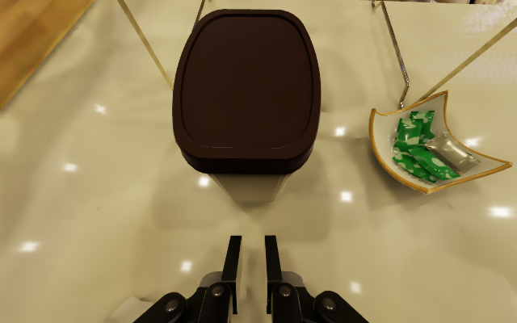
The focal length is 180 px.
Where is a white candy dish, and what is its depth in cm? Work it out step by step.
Pixel: (383, 134)
Endpoints: (424, 99), (452, 185)
Size in pixels = √((452 - 424)² + (185 - 99)²) = 90 px
Actual size ≈ 8.8 cm
Distance from the camera = focal length · actual size / size in pixels = 180 · 8.8 / 90 = 17.6 cm
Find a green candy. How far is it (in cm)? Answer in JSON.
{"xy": [436, 169], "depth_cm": 15.4}
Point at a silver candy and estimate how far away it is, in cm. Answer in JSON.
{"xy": [439, 144], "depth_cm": 16.4}
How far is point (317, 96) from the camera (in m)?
0.077
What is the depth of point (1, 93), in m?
0.208
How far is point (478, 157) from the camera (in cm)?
15.8
